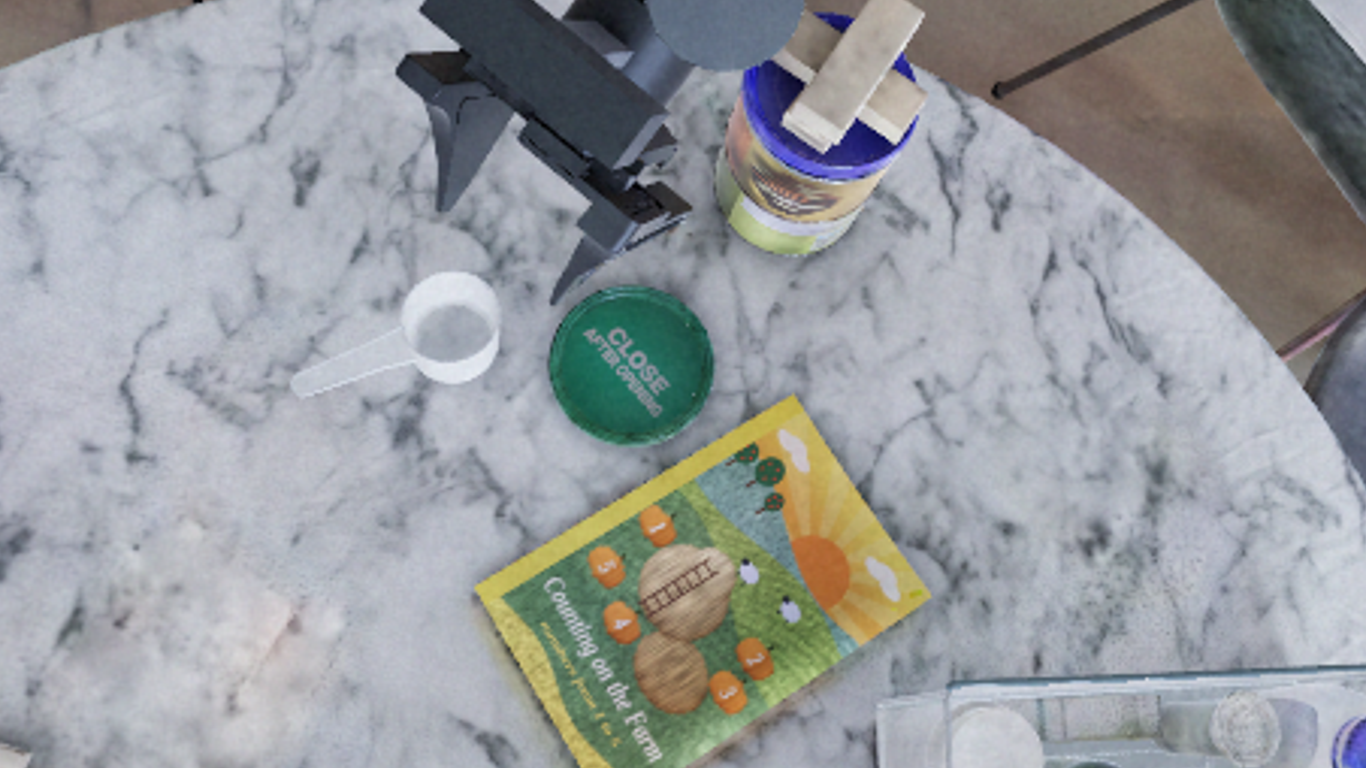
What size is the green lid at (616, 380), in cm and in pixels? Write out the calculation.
Physical size: about 8.6 cm
Edges: (574, 423), (688, 308)
Size in the image = sqrt((688 - 574)^2 + (423 - 308)^2) = 162 px
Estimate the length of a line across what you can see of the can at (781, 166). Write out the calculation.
Physical size: about 7.8 cm
Edges: (725, 144), (866, 199)
Size in the image = sqrt((866 - 725)^2 + (199 - 144)^2) = 151 px
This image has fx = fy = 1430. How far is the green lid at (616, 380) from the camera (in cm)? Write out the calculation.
Depth = focal length * physical size / size in the image = 1430 * 8.6 / 162 = 75.9 cm
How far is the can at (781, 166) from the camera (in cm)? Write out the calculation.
Depth = focal length * physical size / size in the image = 1430 * 7.8 / 151 = 73.9 cm
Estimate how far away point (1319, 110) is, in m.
1.279
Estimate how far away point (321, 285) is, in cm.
73.2
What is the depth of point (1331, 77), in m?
1.308
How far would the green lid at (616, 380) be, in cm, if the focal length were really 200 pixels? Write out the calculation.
Depth = focal length * physical size / size in the image = 200 * 8.6 / 162 = 10.6 cm
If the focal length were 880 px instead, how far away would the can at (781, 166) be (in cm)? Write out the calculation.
Depth = focal length * physical size / size in the image = 880 * 7.8 / 151 = 45.5 cm
